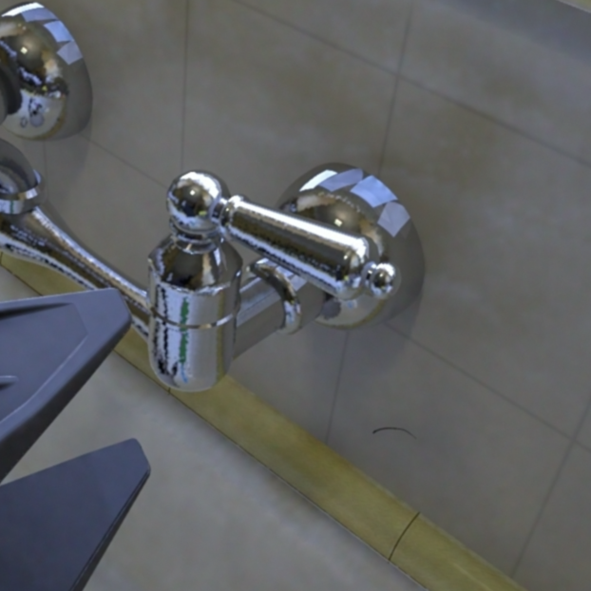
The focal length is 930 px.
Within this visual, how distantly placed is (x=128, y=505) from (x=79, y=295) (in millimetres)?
60

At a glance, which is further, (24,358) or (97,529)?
(97,529)

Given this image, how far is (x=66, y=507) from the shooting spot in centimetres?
23.4

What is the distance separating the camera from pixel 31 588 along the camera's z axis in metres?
0.22

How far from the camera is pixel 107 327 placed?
8.04 inches

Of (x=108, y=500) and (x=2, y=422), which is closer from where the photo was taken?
(x=2, y=422)

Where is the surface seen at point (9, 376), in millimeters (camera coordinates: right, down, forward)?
(-59, 17, 189)

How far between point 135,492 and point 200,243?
0.286ft

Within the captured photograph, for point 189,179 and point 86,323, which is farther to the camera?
point 189,179

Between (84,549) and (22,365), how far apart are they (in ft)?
0.19

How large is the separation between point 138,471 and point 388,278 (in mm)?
86

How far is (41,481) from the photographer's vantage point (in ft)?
0.79

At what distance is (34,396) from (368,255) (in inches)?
4.42

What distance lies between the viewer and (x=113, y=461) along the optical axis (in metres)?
0.24

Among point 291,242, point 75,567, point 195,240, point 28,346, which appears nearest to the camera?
point 28,346

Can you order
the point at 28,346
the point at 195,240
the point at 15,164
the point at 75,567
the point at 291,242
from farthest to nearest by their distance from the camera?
the point at 15,164 > the point at 195,240 > the point at 291,242 > the point at 75,567 > the point at 28,346

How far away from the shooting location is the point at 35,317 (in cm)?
20.4

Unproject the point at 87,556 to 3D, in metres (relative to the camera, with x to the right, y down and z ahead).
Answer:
(-0.050, 0.063, 0.224)

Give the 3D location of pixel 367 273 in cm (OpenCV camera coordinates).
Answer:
(2.0, -0.6, 26.4)

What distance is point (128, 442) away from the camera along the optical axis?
0.821 ft

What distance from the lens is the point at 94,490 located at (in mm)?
238

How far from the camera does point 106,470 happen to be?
0.797ft

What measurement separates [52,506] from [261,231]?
9.8 centimetres
